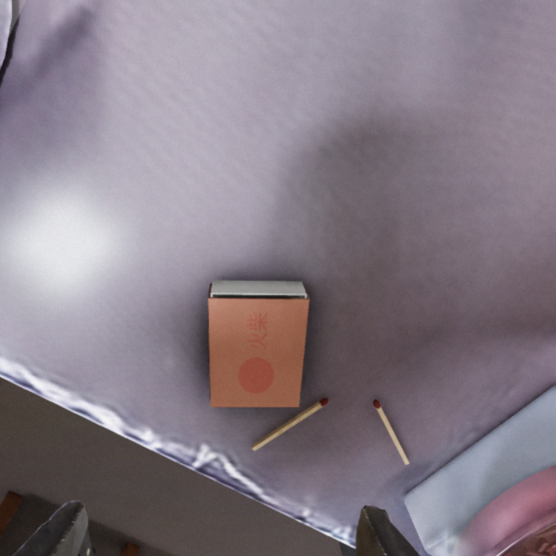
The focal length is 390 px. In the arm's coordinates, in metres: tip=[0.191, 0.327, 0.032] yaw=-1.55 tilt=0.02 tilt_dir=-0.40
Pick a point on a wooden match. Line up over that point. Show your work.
Wooden match: pixel (278, 433)
Spot straight below the gripper: (229, 369)
Offset right in the picture ≈ 0.022 m
Offset up in the picture ≈ -0.041 m
Picture right, in the arm's axes = (cos(yaw), sin(yaw)) = (cos(-1.55), sin(-1.55)) = (0.021, -1.000)
Picture up, in the arm's axes = (-sin(yaw), cos(yaw)) = (1.000, 0.021)
Move = offset right × picture right + offset up × picture up = 0.022 × (0.021, -1.000) + (-0.041) × (1.000, 0.021) = (-0.041, -0.023) m
Goal = tip + move = (0.191, 0.327) + (-0.041, -0.023) = (0.150, 0.304) m
Distance to move = √((-0.041)² + (-0.023)²) = 0.047 m
Lined up before moving (within 0.02 m)? 0.047 ≥ 0.02, so no
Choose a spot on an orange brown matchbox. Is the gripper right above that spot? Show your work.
Orange brown matchbox: pixel (271, 342)
Spot straight below the gripper: (229, 369)
Offset right in the picture ≈ 0.015 m
Offset up in the picture ≈ 0.012 m
Picture right, in the arm's axes = (cos(yaw), sin(yaw)) = (cos(-1.55), sin(-1.55)) = (0.021, -1.000)
Picture up, in the arm's axes = (-sin(yaw), cos(yaw)) = (1.000, 0.021)
Move = offset right × picture right + offset up × picture up = 0.015 × (0.021, -1.000) + 0.012 × (1.000, 0.021) = (0.012, -0.015) m
Goal = tip + move = (0.191, 0.327) + (0.012, -0.015) = (0.203, 0.312) m
Distance to move = √(0.012² + (-0.015)²) = 0.019 m
Lined up (within 0.02 m)? 0.019 < 0.02, so yes
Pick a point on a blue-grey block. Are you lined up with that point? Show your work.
Blue-grey block: pixel (459, 498)
Spot straight below the gripper: (229, 369)
Offset right in the picture ≈ 0.104 m
Offset up in the picture ≈ -0.062 m
Picture right, in the arm's axes = (cos(yaw), sin(yaw)) = (cos(-1.55), sin(-1.55)) = (0.021, -1.000)
Picture up, in the arm's axes = (-sin(yaw), cos(yaw)) = (1.000, 0.021)
Move = offset right × picture right + offset up × picture up = 0.104 × (0.021, -1.000) + (-0.062) × (1.000, 0.021) = (-0.060, -0.105) m
Goal = tip + move = (0.191, 0.327) + (-0.060, -0.105) = (0.131, 0.222) m
Distance to move = √((-0.060)² + (-0.105)²) = 0.121 m
Lined up (within 0.02 m)? 0.121 ≥ 0.02, so no
